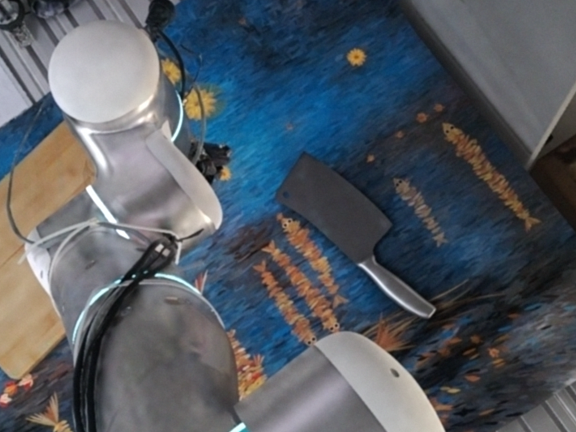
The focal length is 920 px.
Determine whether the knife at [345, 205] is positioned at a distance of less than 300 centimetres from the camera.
Yes
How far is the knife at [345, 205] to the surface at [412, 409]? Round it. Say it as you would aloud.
Eighty-eight centimetres
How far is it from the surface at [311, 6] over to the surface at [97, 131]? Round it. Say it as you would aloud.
Sixty-nine centimetres
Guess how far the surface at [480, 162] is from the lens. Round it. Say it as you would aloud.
One hundred thirty-three centimetres
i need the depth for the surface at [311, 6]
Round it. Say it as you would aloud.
One hundred forty-two centimetres
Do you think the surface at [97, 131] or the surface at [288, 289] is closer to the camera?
The surface at [97, 131]
